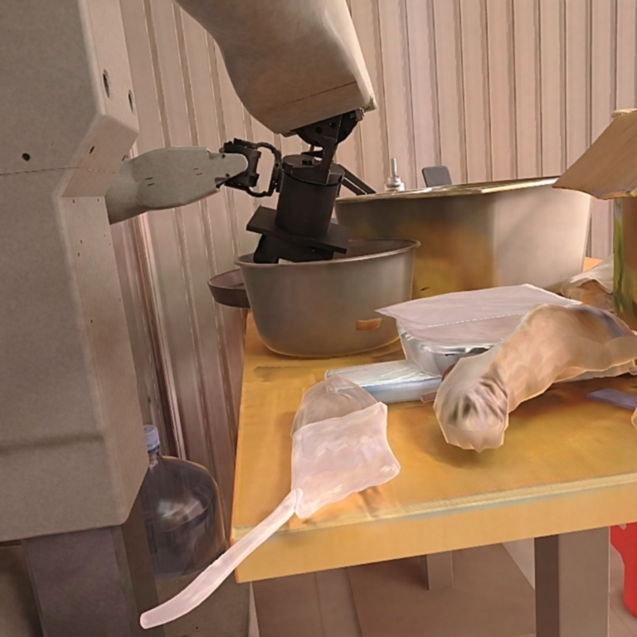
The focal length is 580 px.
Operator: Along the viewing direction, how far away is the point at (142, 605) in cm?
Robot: 78.6
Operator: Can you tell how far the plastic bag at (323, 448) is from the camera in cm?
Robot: 32.6
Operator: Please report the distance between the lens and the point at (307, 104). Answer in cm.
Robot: 45.4
